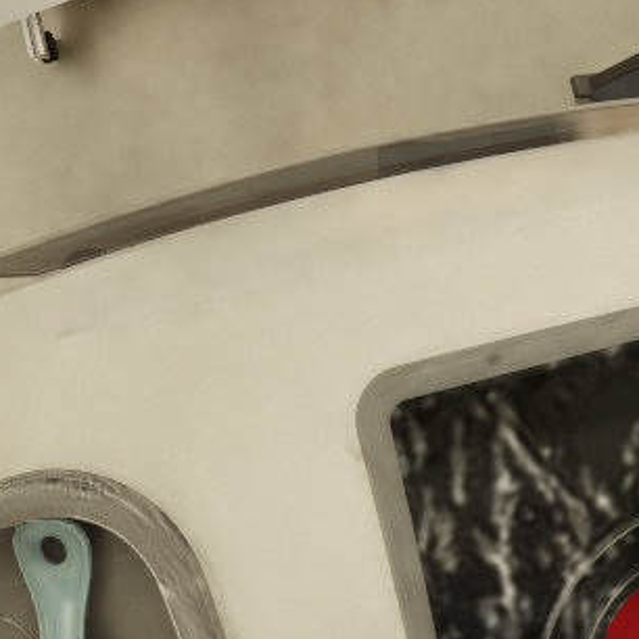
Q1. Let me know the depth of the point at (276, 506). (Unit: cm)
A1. 17.4 cm

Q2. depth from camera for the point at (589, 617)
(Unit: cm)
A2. 17.7 cm

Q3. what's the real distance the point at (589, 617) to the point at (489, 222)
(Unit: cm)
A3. 11.5 cm

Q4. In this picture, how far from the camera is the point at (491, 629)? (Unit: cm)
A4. 17.5 cm

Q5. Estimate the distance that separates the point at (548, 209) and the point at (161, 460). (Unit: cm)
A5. 11.9 cm

